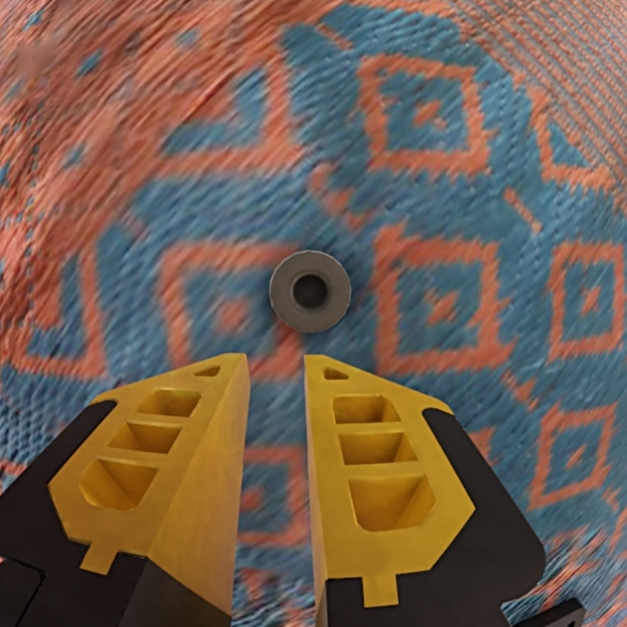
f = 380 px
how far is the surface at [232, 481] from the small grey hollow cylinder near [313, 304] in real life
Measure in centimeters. roughly 5.9 centimeters
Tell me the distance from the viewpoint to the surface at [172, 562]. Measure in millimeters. roughly 40 millimeters
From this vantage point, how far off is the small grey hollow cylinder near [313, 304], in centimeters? roughly 11.6 centimeters
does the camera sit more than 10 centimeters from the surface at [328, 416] no
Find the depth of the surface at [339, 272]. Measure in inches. roughly 4.2 inches
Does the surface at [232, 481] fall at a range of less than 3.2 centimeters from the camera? no
